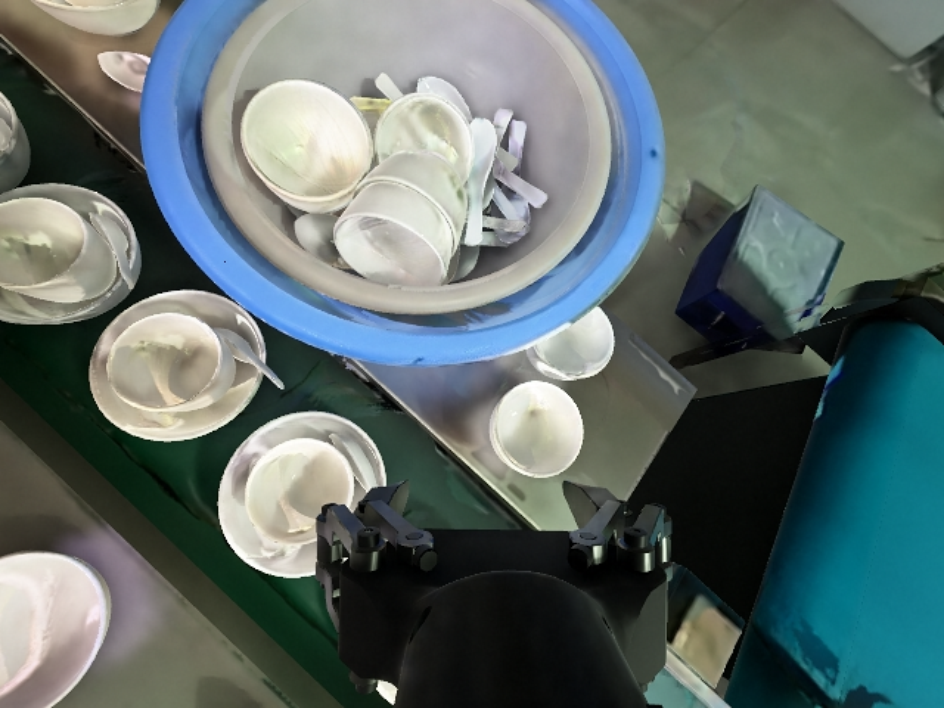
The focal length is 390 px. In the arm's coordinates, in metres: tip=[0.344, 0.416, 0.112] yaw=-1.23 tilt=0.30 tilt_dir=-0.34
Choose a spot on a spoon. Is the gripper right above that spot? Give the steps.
Spoon: pixel (525, 191)
Spot straight below the gripper: (450, 472)
Gap right in the picture ≈ 0.048 m
Gap up in the picture ≈ 0.235 m
Picture right, in the arm's axes = (cos(yaw), sin(yaw)) = (cos(-1.23), sin(-1.23)) = (0.334, -0.942)
Picture up, in the arm's axes = (-sin(yaw), cos(yaw)) = (0.942, 0.334)
Move = gap right * picture right + gap up * picture up = 0.048 * (0.334, -0.942) + 0.235 * (0.942, 0.334) = (0.237, 0.033) m
Goal = tip + move = (0.344, 0.416) + (0.237, 0.033) = (0.581, 0.449) m
Distance to move = sqrt(0.237^2 + 0.033^2) = 0.239 m
Lined up (within 0.02 m)? 0.239 >= 0.02, so no
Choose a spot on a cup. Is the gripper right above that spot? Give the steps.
Cup: pixel (527, 418)
Spot straight below the gripper: (450, 472)
Gap right in the picture ≈ 0.059 m
Gap up in the picture ≈ 0.047 m
Picture right, in the arm's axes = (cos(yaw), sin(yaw)) = (cos(-1.23), sin(-1.23)) = (0.334, -0.942)
Picture up, in the arm's axes = (-sin(yaw), cos(yaw)) = (0.942, 0.334)
Move = gap right * picture right + gap up * picture up = 0.059 * (0.334, -0.942) + 0.047 * (0.942, 0.334) = (0.064, -0.040) m
Goal = tip + move = (0.344, 0.416) + (0.064, -0.040) = (0.408, 0.376) m
Distance to move = sqrt(0.064^2 + (-0.040)^2) = 0.075 m
Lined up (within 0.02 m)? 0.075 >= 0.02, so no
